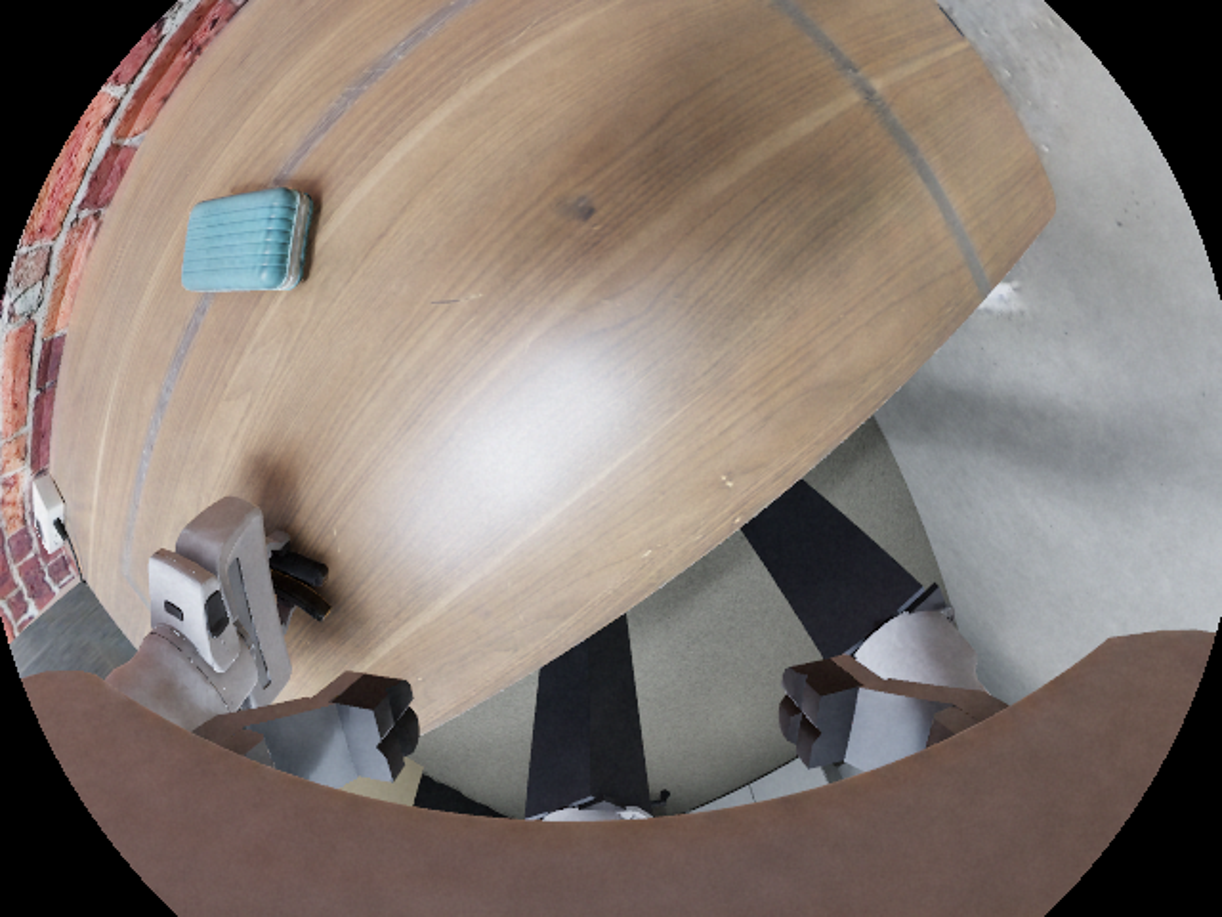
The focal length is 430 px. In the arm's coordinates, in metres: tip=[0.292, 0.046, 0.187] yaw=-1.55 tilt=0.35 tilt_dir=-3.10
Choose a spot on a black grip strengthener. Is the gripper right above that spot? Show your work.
Black grip strengthener: pixel (316, 575)
Where the gripper would land: (590, 426)
Error right in the picture ≈ -0.247 m
Error up in the picture ≈ -0.116 m
Picture right, in the arm's axes = (cos(yaw), sin(yaw)) = (cos(-1.55), sin(-1.55)) = (0.021, -1.000)
Picture up, in the arm's axes = (-sin(yaw), cos(yaw)) = (1.000, 0.021)
Move = error right · picture right + error up · picture up = -0.247 · (0.021, -1.000) + (-0.116) · (1.000, 0.021) = (-0.121, 0.245) m
Goal = tip + move = (0.292, 0.046) + (-0.121, 0.245) = (0.171, 0.291) m
Length of the move = √((-0.121)² + 0.245²) = 0.273 m
Lined up (within 0.02 m)? 0.273 ≥ 0.02, so no
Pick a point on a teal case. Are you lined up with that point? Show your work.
Teal case: pixel (252, 237)
Where the gripper would land: (590, 426)
Error right in the picture ≈ -0.233 m
Error up in the picture ≈ 0.161 m
Picture right, in the arm's axes = (cos(yaw), sin(yaw)) = (cos(-1.55), sin(-1.55)) = (0.021, -1.000)
Picture up, in the arm's axes = (-sin(yaw), cos(yaw)) = (1.000, 0.021)
Move = error right · picture right + error up · picture up = -0.233 · (0.021, -1.000) + 0.161 · (1.000, 0.021) = (0.156, 0.236) m
Goal = tip + move = (0.292, 0.046) + (0.156, 0.236) = (0.448, 0.282) m
Length of the move = √(0.156² + 0.236²) = 0.283 m
Lined up (within 0.02 m)? 0.283 ≥ 0.02, so no
